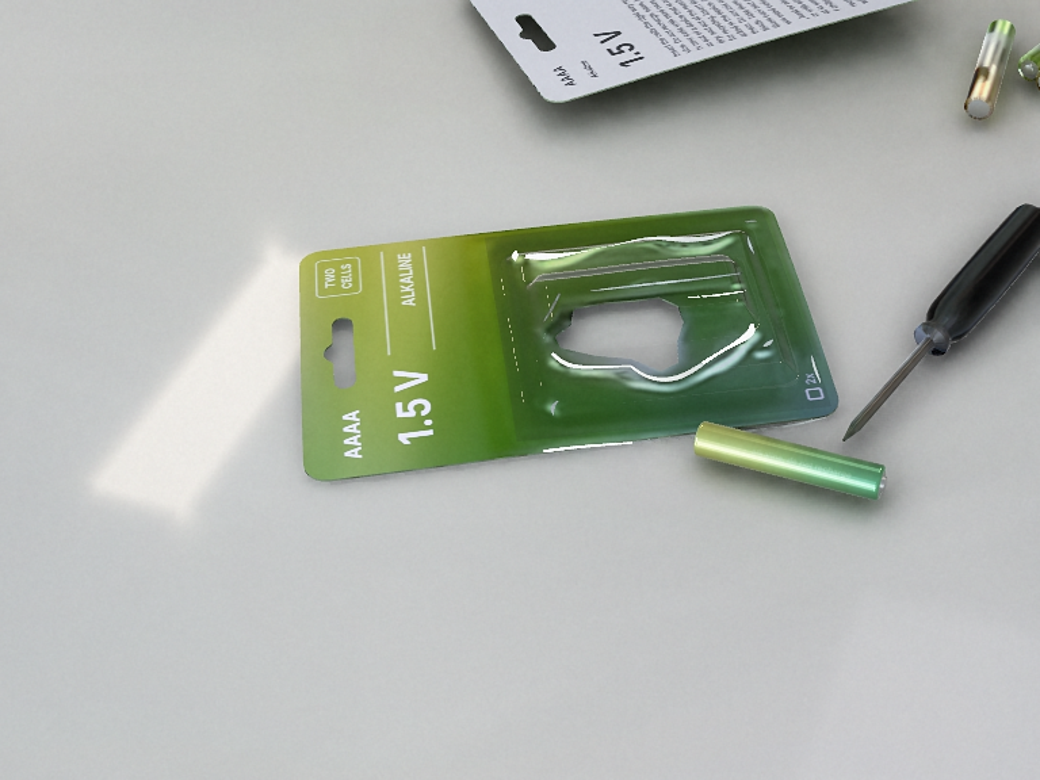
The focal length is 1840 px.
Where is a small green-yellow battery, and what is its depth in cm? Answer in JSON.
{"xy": [710, 446], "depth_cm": 39.6}
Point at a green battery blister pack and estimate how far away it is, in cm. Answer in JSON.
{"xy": [425, 359], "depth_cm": 42.8}
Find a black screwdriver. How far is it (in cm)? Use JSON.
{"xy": [991, 262], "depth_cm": 43.1}
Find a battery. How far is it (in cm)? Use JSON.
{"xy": [997, 58], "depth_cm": 50.0}
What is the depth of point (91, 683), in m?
0.36
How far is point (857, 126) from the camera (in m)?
0.49
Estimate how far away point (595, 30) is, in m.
0.52
